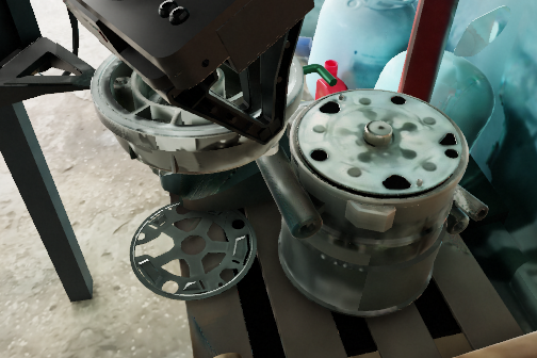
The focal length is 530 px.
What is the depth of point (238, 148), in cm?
24.5
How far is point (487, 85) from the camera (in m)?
1.015
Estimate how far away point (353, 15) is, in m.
1.184
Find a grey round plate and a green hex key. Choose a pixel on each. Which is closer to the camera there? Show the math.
Grey round plate: pixel (236, 247), depth ≈ 40.9 cm
Green hex key: pixel (332, 82), depth ≈ 46.7 cm
Depths: 40.9 < 46.7
Answer: grey round plate
